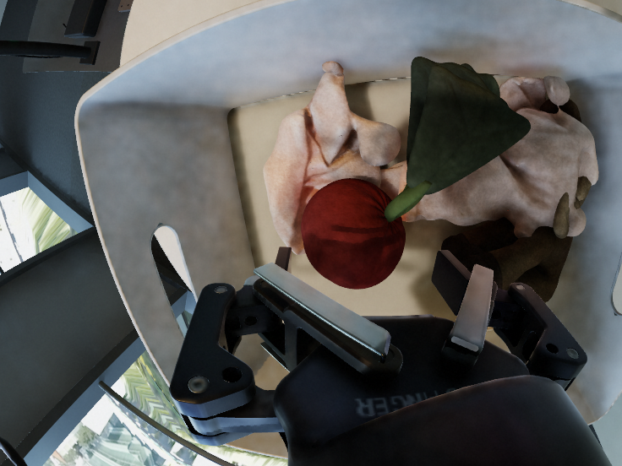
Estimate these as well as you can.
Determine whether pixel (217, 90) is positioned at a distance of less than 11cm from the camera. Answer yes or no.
No
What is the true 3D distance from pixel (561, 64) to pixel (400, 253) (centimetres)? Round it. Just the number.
20
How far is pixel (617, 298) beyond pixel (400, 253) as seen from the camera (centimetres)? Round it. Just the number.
3
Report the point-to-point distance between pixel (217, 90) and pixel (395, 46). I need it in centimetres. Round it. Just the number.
12
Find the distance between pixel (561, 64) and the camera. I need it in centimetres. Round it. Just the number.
12
